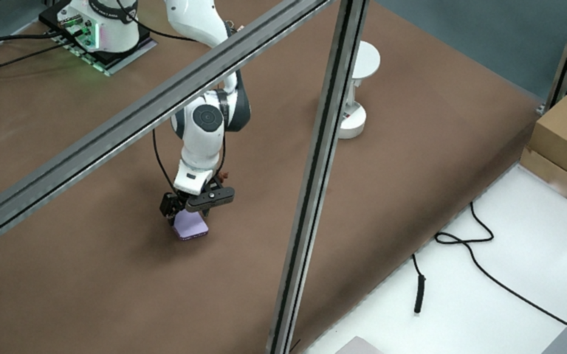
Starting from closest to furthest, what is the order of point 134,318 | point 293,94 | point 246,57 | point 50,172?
point 50,172
point 246,57
point 134,318
point 293,94

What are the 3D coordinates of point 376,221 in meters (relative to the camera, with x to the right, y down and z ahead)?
(0.228, 0.110, 4.534)

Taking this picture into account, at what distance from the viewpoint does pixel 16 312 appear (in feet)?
13.707

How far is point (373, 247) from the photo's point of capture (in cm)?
446.8

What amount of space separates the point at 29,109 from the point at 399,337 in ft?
3.645

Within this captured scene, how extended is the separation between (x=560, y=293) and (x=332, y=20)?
1.065 metres

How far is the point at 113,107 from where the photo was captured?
4691mm

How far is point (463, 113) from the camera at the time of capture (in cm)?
486.6

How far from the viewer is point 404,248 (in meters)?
4.482

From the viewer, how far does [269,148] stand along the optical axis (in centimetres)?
466.8

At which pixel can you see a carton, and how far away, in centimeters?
(536, 167), 472.2 centimeters

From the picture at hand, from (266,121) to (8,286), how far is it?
34.32 inches

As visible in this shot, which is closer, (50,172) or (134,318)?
(50,172)

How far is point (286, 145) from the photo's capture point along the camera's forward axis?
15.368 feet

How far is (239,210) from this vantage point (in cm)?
450.1

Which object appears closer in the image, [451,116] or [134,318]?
[134,318]

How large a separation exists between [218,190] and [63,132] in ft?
1.773

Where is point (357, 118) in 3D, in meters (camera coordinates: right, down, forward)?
(0.191, -0.151, 4.736)
